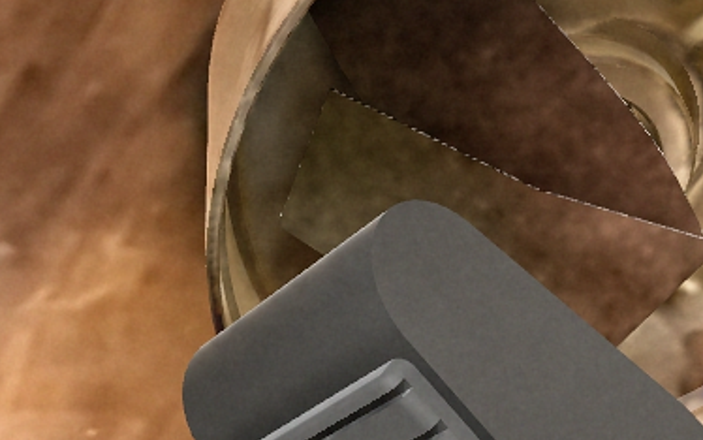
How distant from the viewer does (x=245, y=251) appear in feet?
0.576

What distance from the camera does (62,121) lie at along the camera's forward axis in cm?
17.4

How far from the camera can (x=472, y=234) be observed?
0.092 meters

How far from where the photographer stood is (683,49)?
6.84 inches

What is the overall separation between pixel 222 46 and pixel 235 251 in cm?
2.8

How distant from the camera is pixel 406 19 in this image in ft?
0.530

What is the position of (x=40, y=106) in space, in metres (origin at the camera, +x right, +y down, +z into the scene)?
(-0.040, -0.015, 0.172)

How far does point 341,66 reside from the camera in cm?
16.3

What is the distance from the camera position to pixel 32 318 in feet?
0.624

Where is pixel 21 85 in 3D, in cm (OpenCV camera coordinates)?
(-4.2, -1.7, 17.0)

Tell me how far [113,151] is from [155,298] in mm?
25

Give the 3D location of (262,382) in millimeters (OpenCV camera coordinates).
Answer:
(-6, 11, 92)

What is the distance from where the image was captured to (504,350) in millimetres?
88

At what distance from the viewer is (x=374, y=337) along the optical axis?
8.4cm
